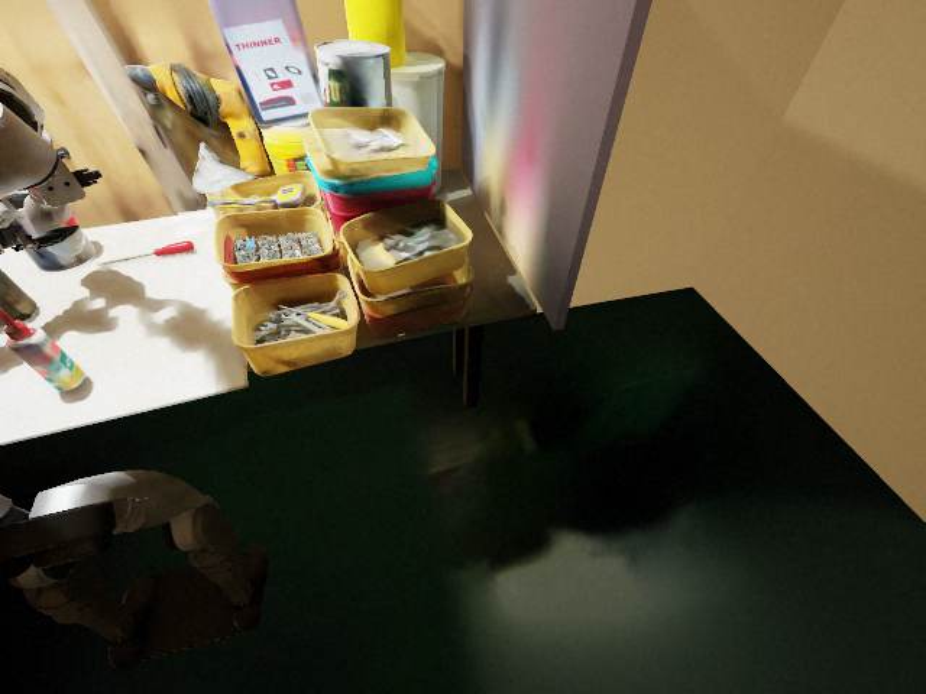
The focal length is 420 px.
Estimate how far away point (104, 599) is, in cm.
96.8
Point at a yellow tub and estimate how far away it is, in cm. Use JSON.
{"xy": [243, 320], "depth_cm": 76.2}
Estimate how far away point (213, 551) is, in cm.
91.6
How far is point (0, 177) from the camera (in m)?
0.40
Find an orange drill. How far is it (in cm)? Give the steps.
Pixel: (224, 103)
Edge pixels: (203, 125), (246, 107)
Size in the image = √((246 - 203)² + (125 - 107)²) = 47 px
Actual size ≈ 10.6 cm
Depth = focal length · actual size / size in the image = 420 · 10.6 / 47 = 94.7 cm
